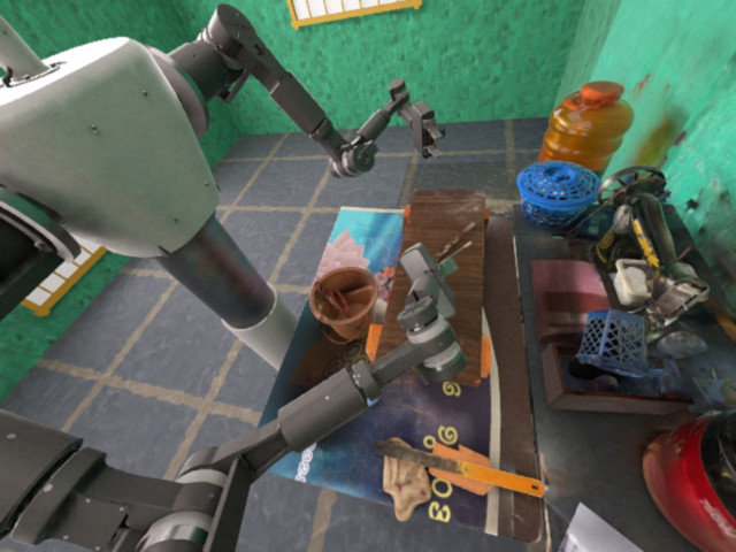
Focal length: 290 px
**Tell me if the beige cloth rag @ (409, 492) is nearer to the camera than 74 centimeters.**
Yes.

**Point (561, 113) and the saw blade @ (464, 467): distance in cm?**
Roughly 122.0 centimeters.

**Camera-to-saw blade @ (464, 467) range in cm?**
Roughly 56.1 centimeters.

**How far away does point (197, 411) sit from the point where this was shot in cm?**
Roughly 159.4 centimeters.

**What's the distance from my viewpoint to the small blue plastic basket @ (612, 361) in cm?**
Roughly 53.9 centimeters.

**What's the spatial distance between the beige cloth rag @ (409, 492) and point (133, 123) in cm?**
Roughly 79.2 centimeters.

